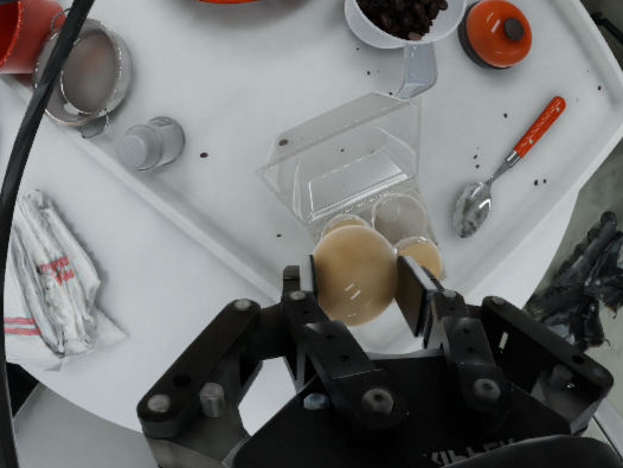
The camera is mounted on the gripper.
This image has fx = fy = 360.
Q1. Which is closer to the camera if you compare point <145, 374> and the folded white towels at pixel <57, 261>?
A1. folded white towels at pixel <57, 261>

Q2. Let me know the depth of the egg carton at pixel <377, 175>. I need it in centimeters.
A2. 28.5

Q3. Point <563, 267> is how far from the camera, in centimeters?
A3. 118.0

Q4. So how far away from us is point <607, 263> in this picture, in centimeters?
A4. 108.7

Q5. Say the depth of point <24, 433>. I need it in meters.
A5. 0.470

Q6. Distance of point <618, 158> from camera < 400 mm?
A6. nope

